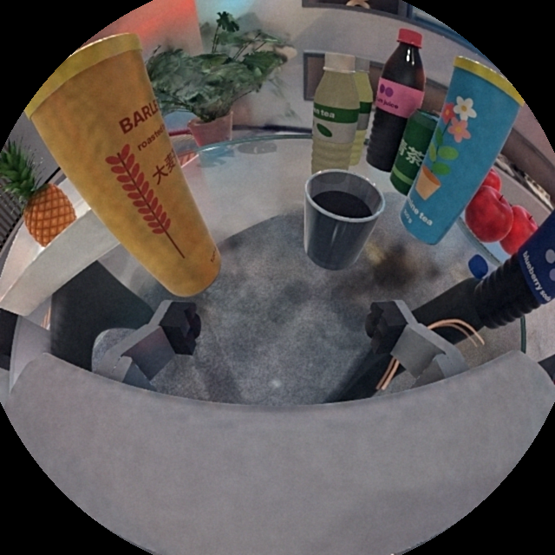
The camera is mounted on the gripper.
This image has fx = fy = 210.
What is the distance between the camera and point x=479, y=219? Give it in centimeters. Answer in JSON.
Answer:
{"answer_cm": 16.5}
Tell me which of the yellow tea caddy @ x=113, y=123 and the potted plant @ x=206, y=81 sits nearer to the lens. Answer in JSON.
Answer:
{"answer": "yellow tea caddy"}
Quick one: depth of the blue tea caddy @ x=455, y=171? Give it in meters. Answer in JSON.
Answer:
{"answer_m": 0.118}
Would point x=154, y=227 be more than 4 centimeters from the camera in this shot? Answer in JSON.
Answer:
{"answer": true}
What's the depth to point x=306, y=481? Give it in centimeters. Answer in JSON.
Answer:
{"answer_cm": 2.4}
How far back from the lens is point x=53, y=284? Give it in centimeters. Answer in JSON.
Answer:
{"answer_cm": 18.3}
